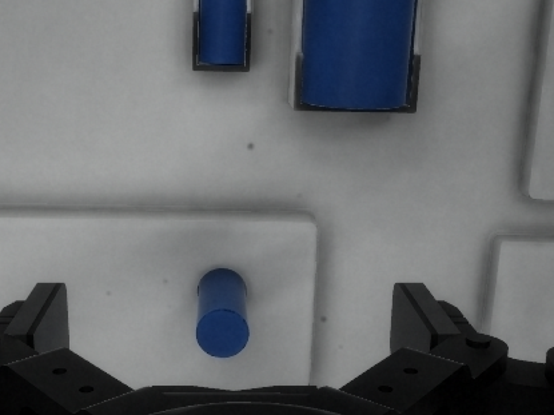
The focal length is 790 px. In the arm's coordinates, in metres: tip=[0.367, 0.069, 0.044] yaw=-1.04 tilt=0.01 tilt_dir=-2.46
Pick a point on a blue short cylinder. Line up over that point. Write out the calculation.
Blue short cylinder: at (222, 303)
Where the gripper would land: (227, 247)
Error right in the picture ≈ -0.002 m
Error up in the picture ≈ -0.008 m
Picture right, in the arm's axes = (cos(yaw), sin(yaw)) = (cos(-1.04), sin(-1.04)) = (0.506, -0.862)
Picture up, in the arm's axes = (-sin(yaw), cos(yaw)) = (0.862, 0.506)
Move = error right × picture right + error up × picture up = -0.002 × (0.506, -0.862) + (-0.008) × (0.862, 0.506) = (-0.008, -0.002) m
New position = tip + move = (0.367, 0.069) + (-0.008, -0.002) = (0.359, 0.067) m
Length of the move = √((-0.008)² + (-0.002)²) = 0.008 m
Lined up before moving (within 0.02 m)? 0.008 < 0.02, so yes
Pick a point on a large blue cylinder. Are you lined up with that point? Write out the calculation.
Large blue cylinder: at (366, 36)
Where the gripper would land: (227, 247)
Error right in the picture ≈ 0.039 m
Error up in the picture ≈ 0.071 m
Picture right, in the arm's axes = (cos(yaw), sin(yaw)) = (cos(-1.04), sin(-1.04)) = (0.506, -0.862)
Picture up, in the arm's axes = (-sin(yaw), cos(yaw)) = (0.862, 0.506)
Move = error right × picture right + error up × picture up = 0.039 × (0.506, -0.862) + 0.071 × (0.862, 0.506) = (0.081, 0.002) m
New position = tip + move = (0.367, 0.069) + (0.081, 0.002) = (0.448, 0.071) m
Length of the move = √(0.081² + 0.002²) = 0.081 m
Lined up (within 0.02 m)? 0.081 ≥ 0.02, so no
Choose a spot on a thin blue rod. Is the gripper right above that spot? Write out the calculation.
Thin blue rod: at (227, 10)
Where the gripper would land: (227, 247)
Error right in the picture ≈ -0.001 m
Error up in the picture ≈ 0.078 m
Picture right, in the arm's axes = (cos(yaw), sin(yaw)) = (cos(-1.04), sin(-1.04)) = (0.506, -0.862)
Picture up, in the arm's axes = (-sin(yaw), cos(yaw)) = (0.862, 0.506)
Move = error right × picture right + error up × picture up = -0.001 × (0.506, -0.862) + 0.078 × (0.862, 0.506) = (0.067, 0.040) m
New position = tip + move = (0.367, 0.069) + (0.067, 0.040) = (0.434, 0.109) m
Length of the move = √(0.067² + 0.040²) = 0.078 m
Lined up (within 0.02 m)? 0.078 ≥ 0.02, so no
